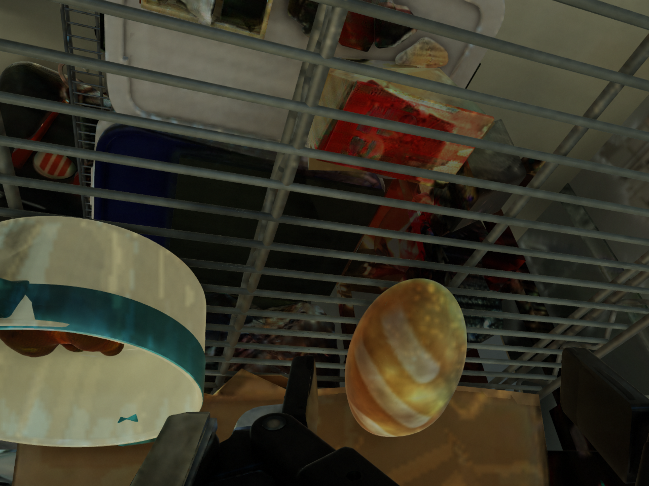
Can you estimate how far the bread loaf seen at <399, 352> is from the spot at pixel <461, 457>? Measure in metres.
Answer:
0.189 metres
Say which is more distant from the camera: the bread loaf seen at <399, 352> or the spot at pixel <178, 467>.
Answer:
The bread loaf seen at <399, 352>
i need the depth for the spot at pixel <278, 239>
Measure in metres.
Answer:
0.787 metres
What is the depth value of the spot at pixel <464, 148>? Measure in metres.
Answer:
0.474 metres
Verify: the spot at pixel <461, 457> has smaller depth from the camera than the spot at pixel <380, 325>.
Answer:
No
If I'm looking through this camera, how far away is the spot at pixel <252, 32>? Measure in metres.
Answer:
0.520 metres
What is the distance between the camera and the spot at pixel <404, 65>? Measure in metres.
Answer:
0.619 metres
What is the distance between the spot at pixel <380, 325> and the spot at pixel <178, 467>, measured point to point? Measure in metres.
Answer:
0.143 metres
